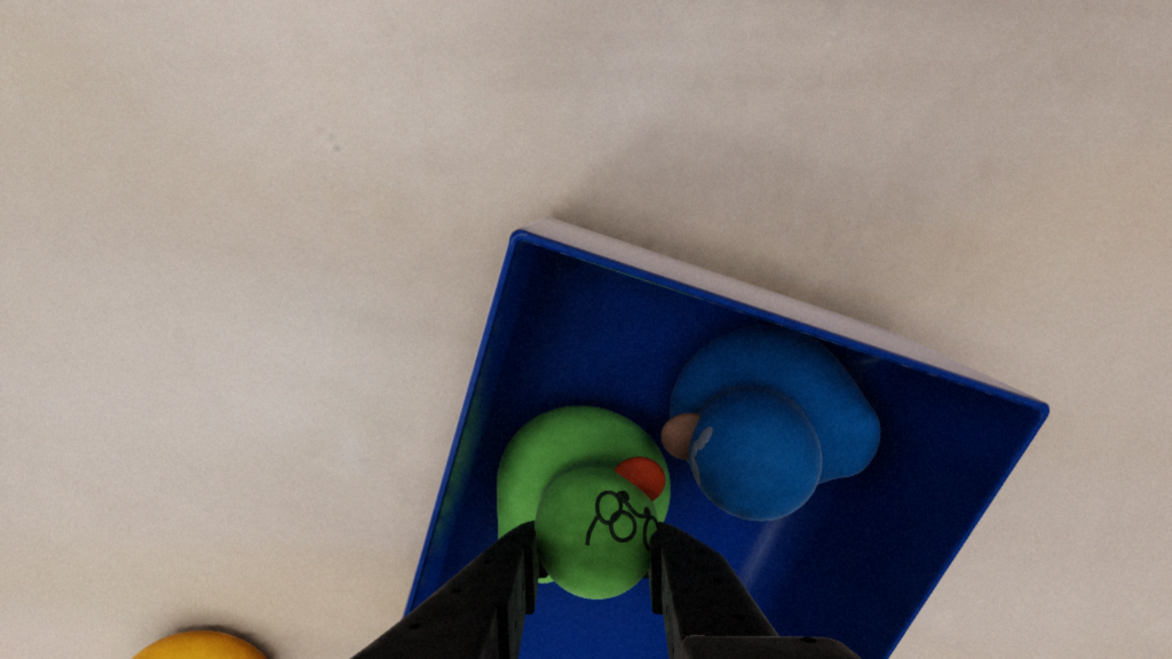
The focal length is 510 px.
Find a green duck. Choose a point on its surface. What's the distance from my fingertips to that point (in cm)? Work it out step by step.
Where the fingertips would meet: at (609, 531), depth ≈ 11.8 cm
Green duck: at (612, 470), depth ≈ 10.9 cm
Forward = object depth - fingertip depth = 10.9 - 11.8 = -0.9 cm
Right of the fingertips ≈ 0.0 cm
Down from the fingertips ≈ -1.6 cm
Distance = sqrt(forward^2 + right^2 + down^2) = sqrt((-0.9)^2 + 0.0^2 + (-1.6)^2) = 1.8 cm
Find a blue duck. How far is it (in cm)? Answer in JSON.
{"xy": [781, 421], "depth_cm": 9.9}
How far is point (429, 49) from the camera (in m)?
0.116
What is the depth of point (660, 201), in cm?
12.6
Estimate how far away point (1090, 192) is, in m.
0.124
